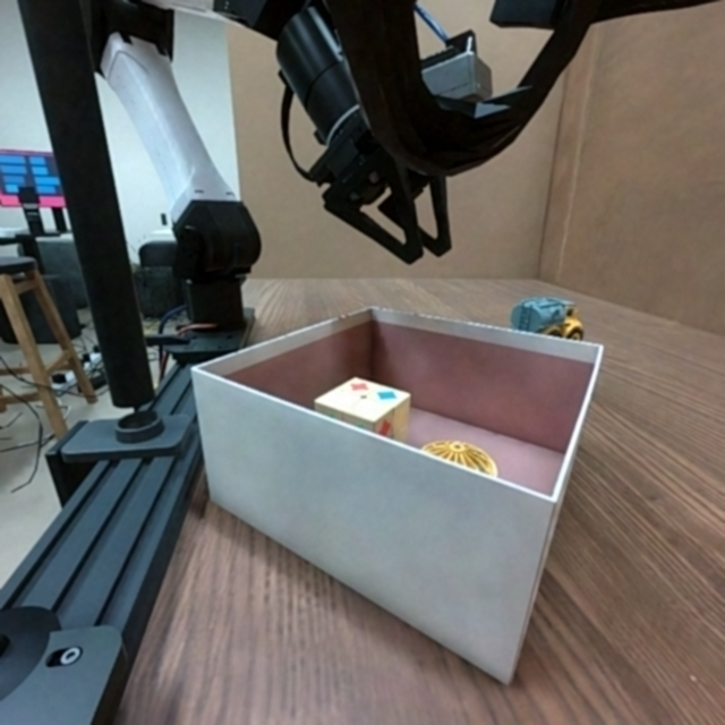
Prompt: hey which is further back, the spot at pixel (100, 589) or the spot at pixel (92, 281)
Response: The spot at pixel (92, 281)

Prompt: The spot at pixel (593, 701) is how far from the spot at pixel (100, 589)?
Response: 20.7 centimeters

Prompt: Camera distance of the spot at pixel (593, 701)?
Response: 15.3 centimeters

Prompt: Say the depth of the spot at pixel (436, 512).
Response: 15.0 centimeters

Prompt: Distance of the spot at pixel (23, 331) relative to the spot at pixel (92, 281)?
Response: 168.6 centimeters

Prompt: Straight-line distance, the spot at pixel (40, 52) to the spot at pixel (436, 512)?
Response: 28.2 centimeters

Prompt: What is the depth value of the spot at pixel (23, 331)?
Response: 148.7 centimeters

Prompt: What distance separates the spot at pixel (40, 52) from the camera?
Response: 19.2 centimeters

